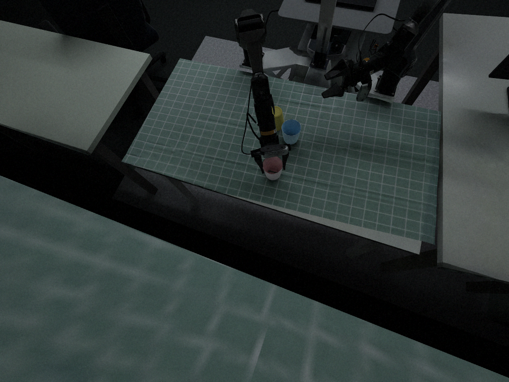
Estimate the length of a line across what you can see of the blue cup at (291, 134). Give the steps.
True size: about 9.6 cm
Edge pixels: (291, 119), (291, 144)
Size in pixels = 144 - 119 = 25 px
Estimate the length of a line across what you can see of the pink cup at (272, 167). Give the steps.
True size: about 7.6 cm
Edge pixels: (263, 170), (282, 166)
Size in pixels = sqrt((282 - 263)^2 + (170 - 166)^2) = 19 px
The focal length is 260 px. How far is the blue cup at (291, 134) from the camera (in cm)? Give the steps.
Depth = focal length * true size / size in pixels = 260 * 9.6 / 25 = 99.8 cm
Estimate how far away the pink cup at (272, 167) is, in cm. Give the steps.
Depth = focal length * true size / size in pixels = 260 * 7.6 / 19 = 104.0 cm
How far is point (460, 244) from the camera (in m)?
0.867
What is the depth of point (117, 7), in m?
1.450
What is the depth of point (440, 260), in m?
0.868
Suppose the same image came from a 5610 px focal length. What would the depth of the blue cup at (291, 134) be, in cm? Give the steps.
Depth = focal length * true size / size in pixels = 5610 * 9.6 / 25 = 2154.2 cm
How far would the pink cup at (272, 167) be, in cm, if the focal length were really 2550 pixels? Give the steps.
Depth = focal length * true size / size in pixels = 2550 * 7.6 / 19 = 1020.0 cm
